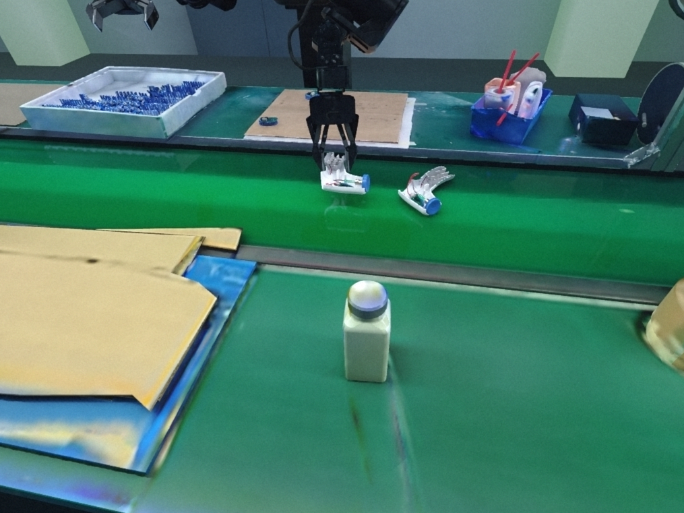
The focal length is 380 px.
The image puts the flat carton at pixel (x=218, y=236) at a depth of 24.2 in.
The image puts the surface at (x=228, y=256) at a depth of 23.5 in.
The image puts the small white bottle at pixel (x=358, y=357) at a depth of 15.7 in.
The image puts the dark box at pixel (x=609, y=129) at a depth of 30.8 in.
